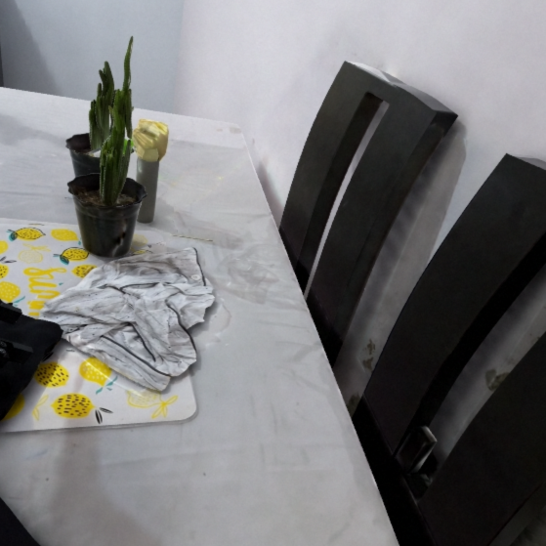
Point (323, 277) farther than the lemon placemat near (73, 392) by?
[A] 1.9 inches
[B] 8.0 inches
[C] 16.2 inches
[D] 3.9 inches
C

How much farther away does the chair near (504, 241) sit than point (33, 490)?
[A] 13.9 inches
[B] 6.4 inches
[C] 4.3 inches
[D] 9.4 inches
B

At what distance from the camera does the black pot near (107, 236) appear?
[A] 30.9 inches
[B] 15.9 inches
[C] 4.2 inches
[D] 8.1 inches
A

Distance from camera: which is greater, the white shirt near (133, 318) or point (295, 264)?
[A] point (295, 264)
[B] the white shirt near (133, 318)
A

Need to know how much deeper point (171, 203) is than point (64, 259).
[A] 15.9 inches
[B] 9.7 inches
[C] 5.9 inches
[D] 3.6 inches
B

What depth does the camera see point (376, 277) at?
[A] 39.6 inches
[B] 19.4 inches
A

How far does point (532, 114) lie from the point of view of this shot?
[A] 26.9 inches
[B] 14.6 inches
A

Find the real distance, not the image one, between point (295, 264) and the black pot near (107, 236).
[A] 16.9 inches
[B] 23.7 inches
A

